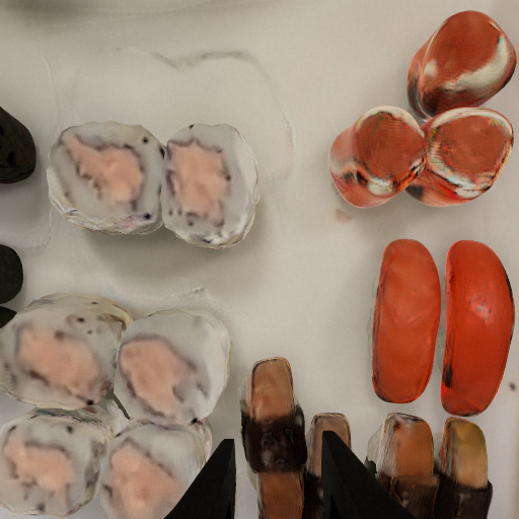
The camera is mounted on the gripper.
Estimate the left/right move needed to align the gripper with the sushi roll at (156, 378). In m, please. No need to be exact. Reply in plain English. With respect to the gripper tips, the lateral displacement of the sushi roll at (156, 378) is 0.04 m left.
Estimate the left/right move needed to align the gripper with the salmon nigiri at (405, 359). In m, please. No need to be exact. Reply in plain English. With respect to the gripper tips, the lateral displacement of the salmon nigiri at (405, 359) is 0.05 m right.
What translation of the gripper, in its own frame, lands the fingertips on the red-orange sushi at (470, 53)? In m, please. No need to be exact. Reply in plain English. Using the gripper's own axes, the move from the fingertips to the red-orange sushi at (470, 53) is 0.07 m right, 0.11 m up and 0.08 m forward.
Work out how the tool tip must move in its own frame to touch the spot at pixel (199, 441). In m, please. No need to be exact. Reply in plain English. The fingertips will meet the spot at pixel (199, 441) after a gripper-frame move of 0.03 m left, 0.03 m down and 0.04 m forward.
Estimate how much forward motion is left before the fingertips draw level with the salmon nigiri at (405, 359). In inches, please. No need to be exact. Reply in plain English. The forward distance from the fingertips along the gripper's axis to the salmon nigiri at (405, 359) is 2 in.
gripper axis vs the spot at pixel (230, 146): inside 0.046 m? no
